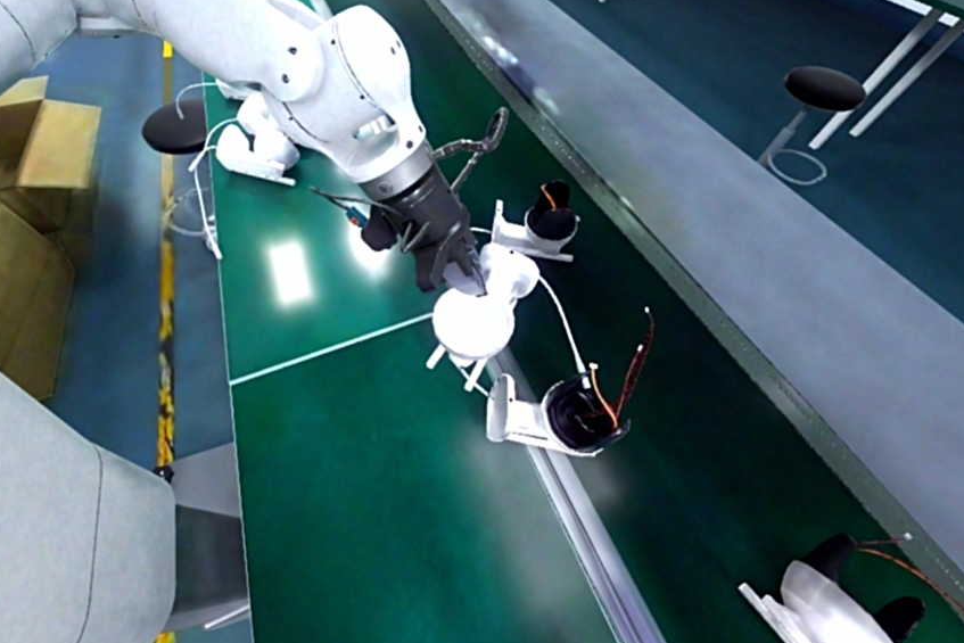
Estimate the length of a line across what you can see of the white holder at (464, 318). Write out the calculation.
Actual span ≈ 14.8 cm
Edge pixels: (450, 358), (514, 250)
Apparent span = √((514 − 450)² + (358 − 250)²) = 126 px
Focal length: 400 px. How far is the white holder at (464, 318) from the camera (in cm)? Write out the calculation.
Depth = focal length × actual span ÷ apparent span = 400 × 14.8 ÷ 126 = 47.0 cm
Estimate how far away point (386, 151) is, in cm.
32.8
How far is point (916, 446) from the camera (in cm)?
55.6
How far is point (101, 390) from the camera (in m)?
1.400
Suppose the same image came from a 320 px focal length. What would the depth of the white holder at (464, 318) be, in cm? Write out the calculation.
Depth = focal length × actual span ÷ apparent span = 320 × 14.8 ÷ 126 = 37.6 cm
